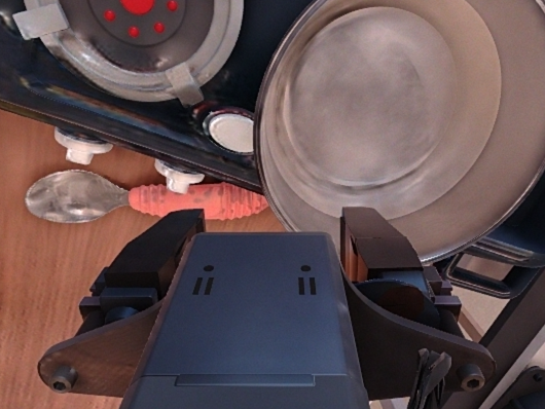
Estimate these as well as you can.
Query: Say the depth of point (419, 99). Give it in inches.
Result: 7.4 inches
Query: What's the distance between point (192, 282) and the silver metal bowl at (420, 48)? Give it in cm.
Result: 15.9 centimetres
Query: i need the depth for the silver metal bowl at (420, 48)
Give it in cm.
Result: 17.8 centimetres
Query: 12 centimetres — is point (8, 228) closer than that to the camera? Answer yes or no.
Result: no
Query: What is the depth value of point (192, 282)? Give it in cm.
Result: 6.6 centimetres
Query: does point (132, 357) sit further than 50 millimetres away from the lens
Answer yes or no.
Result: yes
